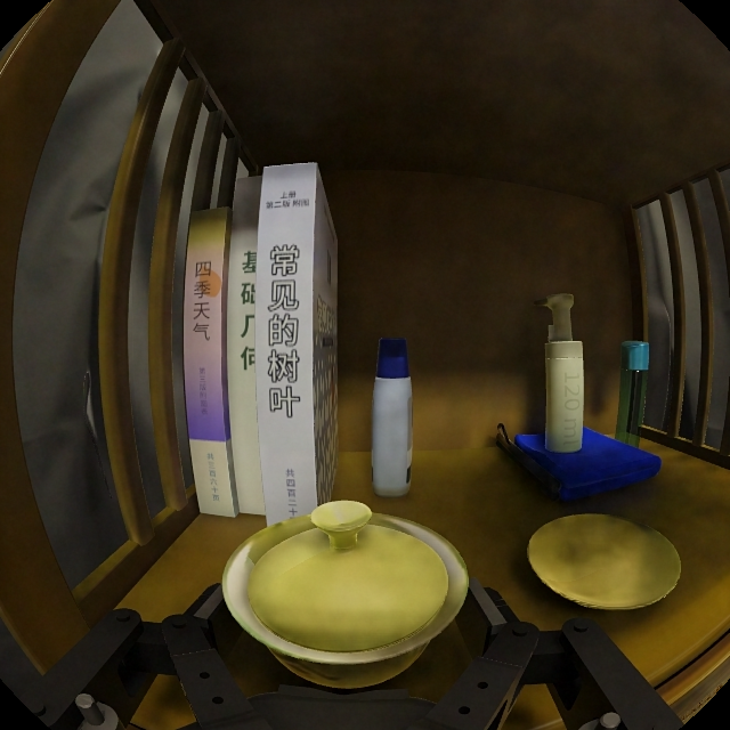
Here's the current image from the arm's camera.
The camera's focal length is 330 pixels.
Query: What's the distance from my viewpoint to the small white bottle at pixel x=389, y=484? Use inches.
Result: 10.5
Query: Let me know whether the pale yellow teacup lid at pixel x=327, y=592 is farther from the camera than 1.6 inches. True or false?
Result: True.
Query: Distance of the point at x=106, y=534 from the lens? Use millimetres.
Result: 584
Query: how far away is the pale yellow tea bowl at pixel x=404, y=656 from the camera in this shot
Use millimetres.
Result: 75
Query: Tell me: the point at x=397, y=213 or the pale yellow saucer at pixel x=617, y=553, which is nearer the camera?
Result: pale yellow saucer at pixel x=617, y=553
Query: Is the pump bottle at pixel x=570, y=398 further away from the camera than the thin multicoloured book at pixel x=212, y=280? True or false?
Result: True.
